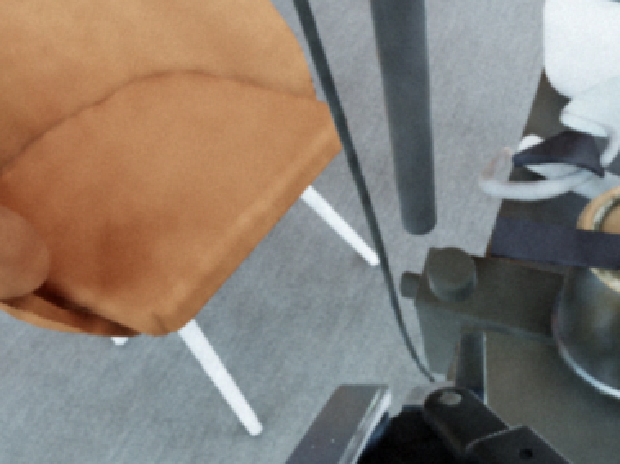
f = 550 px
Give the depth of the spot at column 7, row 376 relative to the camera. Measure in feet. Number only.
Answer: 4.8
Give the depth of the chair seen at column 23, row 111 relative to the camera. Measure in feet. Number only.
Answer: 3.9
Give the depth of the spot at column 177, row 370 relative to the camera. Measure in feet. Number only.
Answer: 4.4
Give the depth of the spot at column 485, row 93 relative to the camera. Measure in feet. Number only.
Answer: 5.6
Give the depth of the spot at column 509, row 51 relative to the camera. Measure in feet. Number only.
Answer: 6.0
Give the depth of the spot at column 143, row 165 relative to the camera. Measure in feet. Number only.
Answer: 3.5
